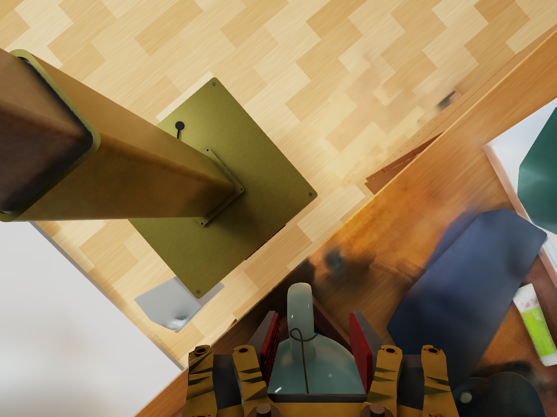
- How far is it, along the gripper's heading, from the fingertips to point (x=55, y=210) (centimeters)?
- Point (x=55, y=210): 11.8 cm.
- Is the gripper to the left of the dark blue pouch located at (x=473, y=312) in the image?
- yes
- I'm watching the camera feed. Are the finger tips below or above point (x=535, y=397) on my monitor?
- The finger tips appear above point (x=535, y=397) in the image.
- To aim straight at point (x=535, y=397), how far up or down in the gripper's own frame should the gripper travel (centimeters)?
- Shift 12.1 cm down to line up.
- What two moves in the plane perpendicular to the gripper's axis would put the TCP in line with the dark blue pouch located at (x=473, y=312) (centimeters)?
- The sideways and vertical offset from the gripper's axis to the dark blue pouch located at (x=473, y=312) is 19.2 cm right and 3.5 cm down.
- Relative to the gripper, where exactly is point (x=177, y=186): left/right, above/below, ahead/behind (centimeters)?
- Go 25.3 cm left, 13.8 cm up and 29.4 cm forward.
